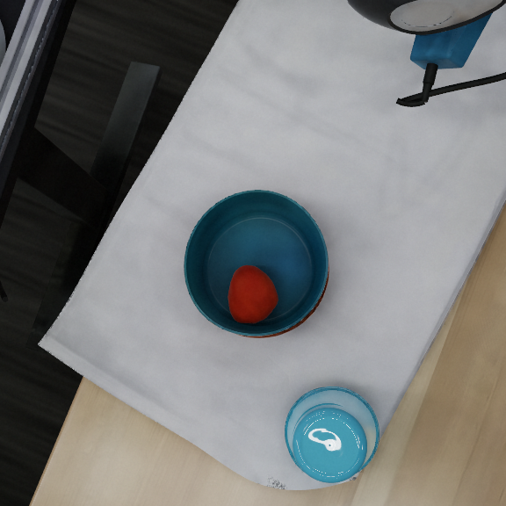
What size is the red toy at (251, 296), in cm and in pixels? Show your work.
Real size ≈ 4.9 cm
Endpoints: (241, 266), (260, 321)
Apparent size = √((260 − 241)² + (321 − 266)²) = 58 px
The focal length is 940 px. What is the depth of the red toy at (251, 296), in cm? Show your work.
Depth = focal length × real size ÷ apparent size = 940 × 4.9 ÷ 58 = 79.4 cm
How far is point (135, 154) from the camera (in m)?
1.912
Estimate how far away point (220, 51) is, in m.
0.872
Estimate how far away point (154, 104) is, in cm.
192.3
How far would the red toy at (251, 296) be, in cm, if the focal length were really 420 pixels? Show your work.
Depth = focal length × real size ÷ apparent size = 420 × 4.9 ÷ 58 = 35.5 cm
